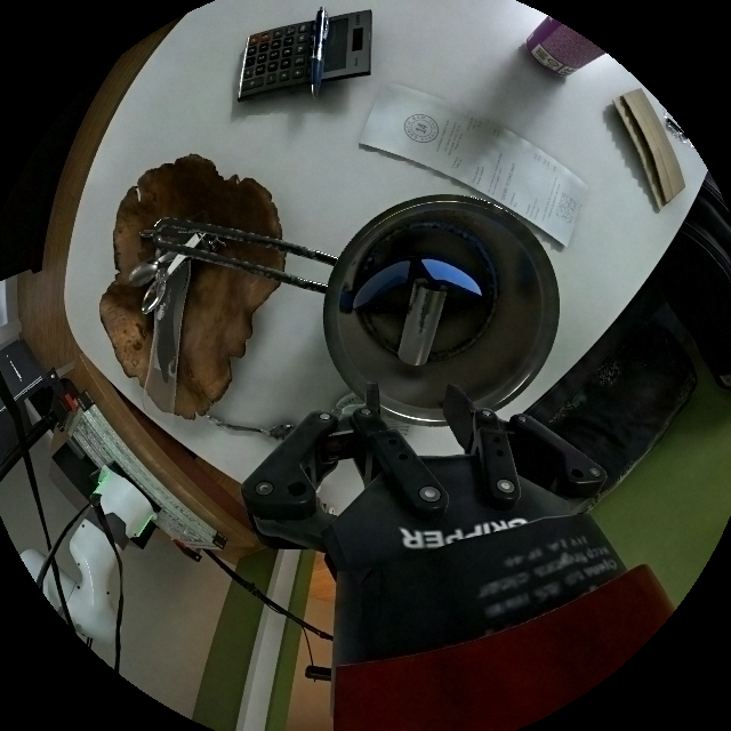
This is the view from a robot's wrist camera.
(1) What depth does the camera see the steel pot at column 471, row 239 at? (in millimeters) Format: JSON
Solution: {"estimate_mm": 234}
(2) depth of the pen at column 316, row 72
(in millimeters) Format: JSON
Solution: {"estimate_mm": 142}
(3) So how far away from us is the paper receipt at column 489, row 168 in this picture? (in millimeters) Format: JSON
Solution: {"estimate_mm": 200}
